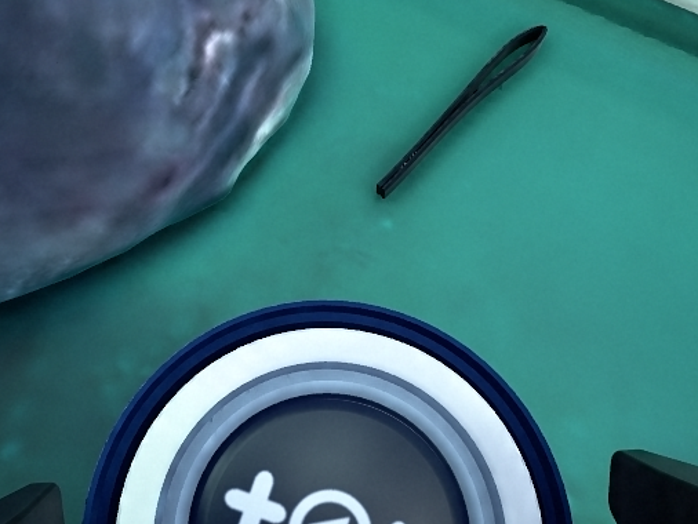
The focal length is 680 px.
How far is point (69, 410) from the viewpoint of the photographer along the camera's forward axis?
0.684ft

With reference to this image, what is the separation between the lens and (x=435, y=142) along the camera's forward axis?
0.804 feet

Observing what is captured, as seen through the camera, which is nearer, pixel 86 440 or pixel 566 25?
pixel 86 440

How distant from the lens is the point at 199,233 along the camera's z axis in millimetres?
233

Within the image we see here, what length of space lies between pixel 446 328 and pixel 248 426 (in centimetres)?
12.2

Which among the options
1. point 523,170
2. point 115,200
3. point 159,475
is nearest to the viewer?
point 159,475

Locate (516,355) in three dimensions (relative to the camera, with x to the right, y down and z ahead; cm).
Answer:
(5.5, 3.1, 22.8)

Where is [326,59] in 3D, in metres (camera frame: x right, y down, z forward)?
(-0.009, -0.076, 0.262)

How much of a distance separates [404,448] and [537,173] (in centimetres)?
15.9

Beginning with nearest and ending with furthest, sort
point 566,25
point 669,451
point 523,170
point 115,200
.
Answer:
point 115,200, point 669,451, point 523,170, point 566,25

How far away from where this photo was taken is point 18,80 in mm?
157

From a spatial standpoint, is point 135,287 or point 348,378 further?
point 135,287

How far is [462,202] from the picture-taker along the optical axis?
24.6 cm

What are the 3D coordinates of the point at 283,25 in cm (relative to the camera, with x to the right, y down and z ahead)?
(-2.1, -7.3, 21.6)

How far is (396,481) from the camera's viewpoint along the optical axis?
117mm

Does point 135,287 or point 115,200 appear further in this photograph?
point 135,287

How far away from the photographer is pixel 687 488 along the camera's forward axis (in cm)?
9.1

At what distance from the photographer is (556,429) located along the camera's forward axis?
22.1 cm

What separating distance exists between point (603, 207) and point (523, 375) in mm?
69

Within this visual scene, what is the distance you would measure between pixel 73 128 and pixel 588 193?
0.174m

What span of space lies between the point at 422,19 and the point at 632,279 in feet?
0.407

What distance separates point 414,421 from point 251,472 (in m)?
0.030

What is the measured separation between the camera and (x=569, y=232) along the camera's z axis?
0.246 m
